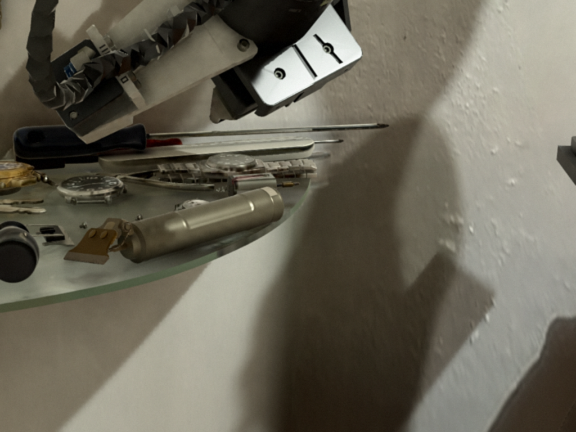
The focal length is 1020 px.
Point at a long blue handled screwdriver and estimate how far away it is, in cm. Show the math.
Location: (59, 136)
Endpoints: (13, 143), (385, 124)
Size in the image = sqrt((385 - 13)**2 + (143 - 124)**2) = 372 px
Real size ~ 28.9 cm
Depth = focal length * real size / size in the image = 1020 * 28.9 / 372 = 79.2 cm
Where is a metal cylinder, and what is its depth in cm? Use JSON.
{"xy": [153, 237], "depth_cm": 57.1}
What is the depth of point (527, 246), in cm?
95.3
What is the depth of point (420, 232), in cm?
91.4
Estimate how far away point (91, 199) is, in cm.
67.8
